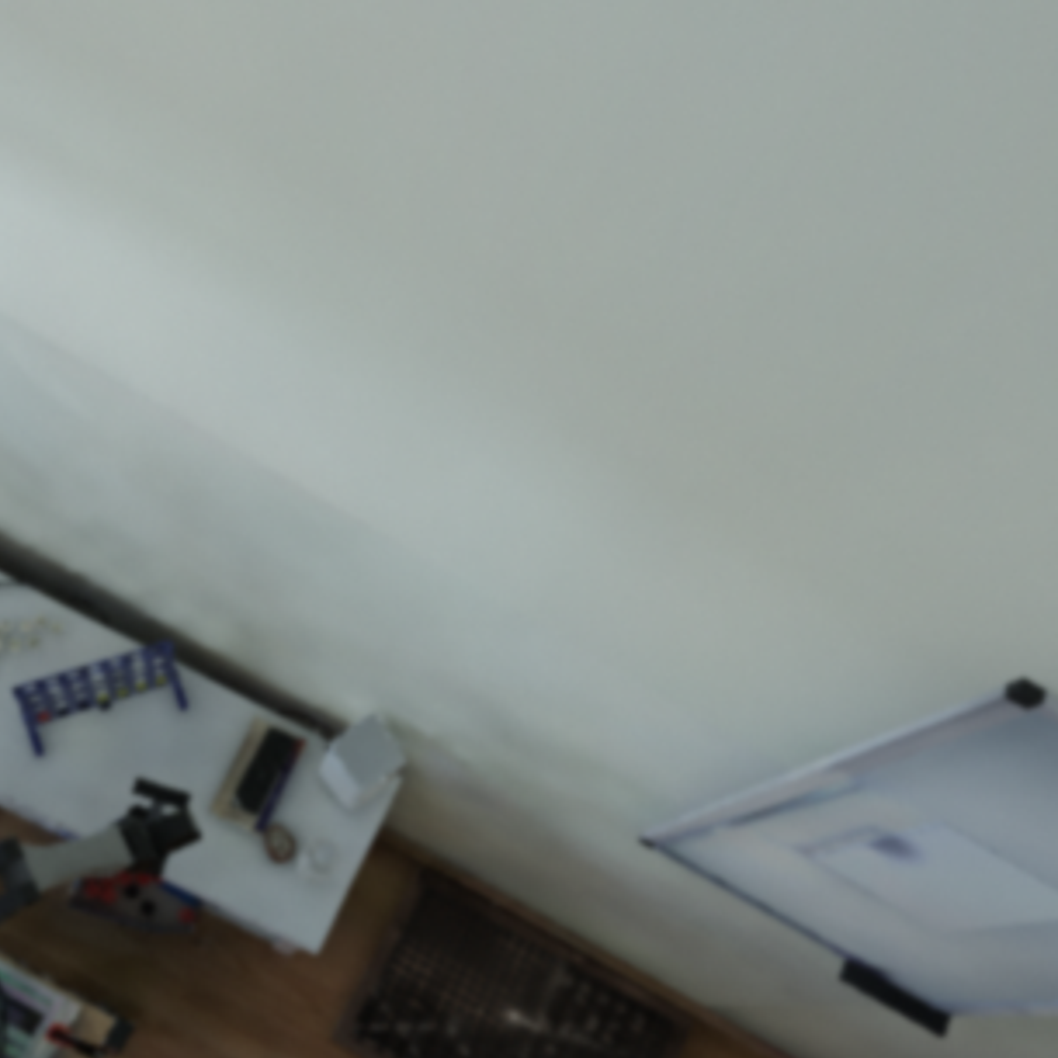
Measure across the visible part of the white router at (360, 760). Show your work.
True size: about 11.3 cm
Opposite edges: (341, 735), (381, 788)
Size in the image = sqrt((381 - 341)^2 + (788 - 735)^2) = 66 px
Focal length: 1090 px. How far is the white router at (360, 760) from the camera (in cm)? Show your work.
Distance = focal length * true size / size in the image = 1090 * 11.3 / 66 = 186.6 cm
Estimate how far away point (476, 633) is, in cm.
145.8
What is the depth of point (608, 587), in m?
1.195
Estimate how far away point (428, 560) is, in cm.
134.4
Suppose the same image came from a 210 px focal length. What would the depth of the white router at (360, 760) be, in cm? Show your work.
Distance = focal length * true size / size in the image = 210 * 11.3 / 66 = 36.0 cm
